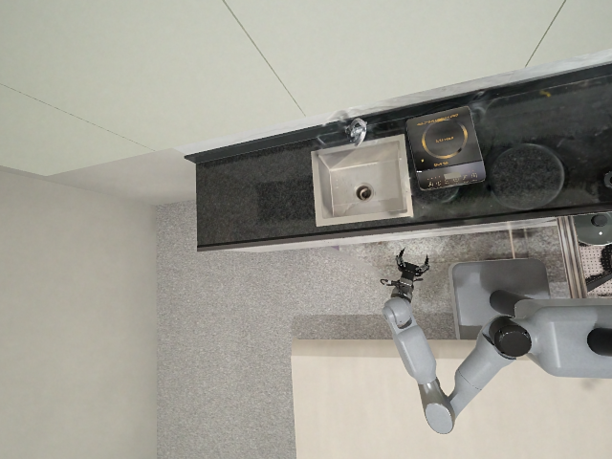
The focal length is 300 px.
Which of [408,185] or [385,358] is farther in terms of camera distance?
[385,358]

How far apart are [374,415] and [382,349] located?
12.28 inches

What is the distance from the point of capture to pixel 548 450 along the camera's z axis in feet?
4.019

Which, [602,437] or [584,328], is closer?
[584,328]

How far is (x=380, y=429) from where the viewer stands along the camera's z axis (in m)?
1.452

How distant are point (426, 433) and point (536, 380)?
0.547m

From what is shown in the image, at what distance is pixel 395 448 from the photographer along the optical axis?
1.422 metres

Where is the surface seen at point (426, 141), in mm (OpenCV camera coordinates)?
(534, -388, 1284)

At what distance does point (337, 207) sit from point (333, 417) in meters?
1.108

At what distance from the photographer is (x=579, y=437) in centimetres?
119.5

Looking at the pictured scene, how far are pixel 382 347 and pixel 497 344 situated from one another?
2.411 feet

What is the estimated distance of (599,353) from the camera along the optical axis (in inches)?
30.28

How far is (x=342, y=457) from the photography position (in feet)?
4.914

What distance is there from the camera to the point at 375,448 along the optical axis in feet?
4.761

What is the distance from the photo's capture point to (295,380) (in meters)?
1.620

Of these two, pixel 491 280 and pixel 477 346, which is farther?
pixel 491 280

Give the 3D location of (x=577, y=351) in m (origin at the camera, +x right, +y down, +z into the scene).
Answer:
(0.752, 0.334, 0.797)

